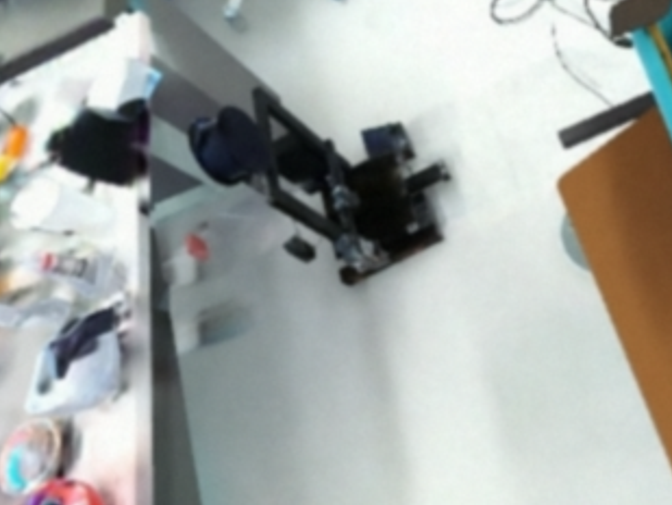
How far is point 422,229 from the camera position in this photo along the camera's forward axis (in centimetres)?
142.4

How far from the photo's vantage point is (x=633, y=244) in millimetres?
588

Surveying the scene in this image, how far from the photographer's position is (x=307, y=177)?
5.243 feet

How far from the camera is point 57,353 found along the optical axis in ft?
2.952

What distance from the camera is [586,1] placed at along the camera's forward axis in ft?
4.570

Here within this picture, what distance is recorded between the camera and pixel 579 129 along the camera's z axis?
693 mm

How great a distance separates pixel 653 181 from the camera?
594 millimetres

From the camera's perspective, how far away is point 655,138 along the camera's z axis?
607mm
